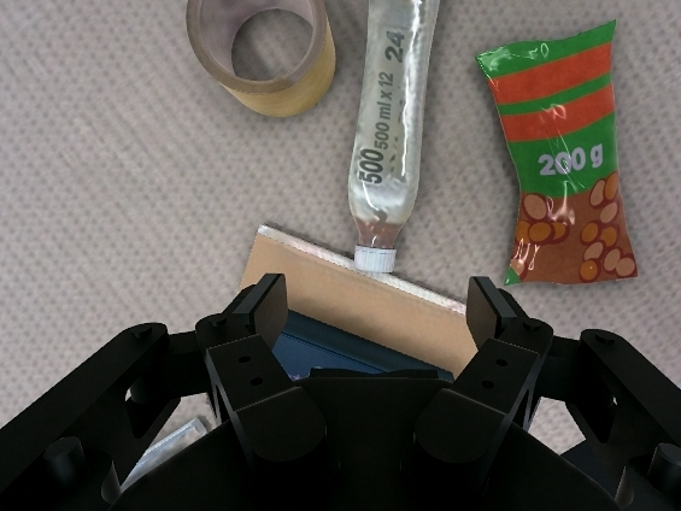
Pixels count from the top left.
### For this image, determine the depth of the clear plastic bottle at 383,105. Round it.
Estimated at 24 cm.

### Where along the depth axis is point 535,109, counting from the camera? Round it.
Maybe 25 cm.

### For this image, determine the depth of point 297,506. Round it.
The camera is 6 cm from point 297,506.

### the camera and point 36,435 more than 11 cm apart?
No

### What's the depth to point 358,130? Round it.
Its depth is about 25 cm.

### Checking: how far is point 203,460 from point 358,130? Round it.
About 22 cm apart.

### Range to point 174,386? Round it.
It's 11 cm away.

### What's the depth of point 203,460 in this frame? Round it.
Estimated at 7 cm.

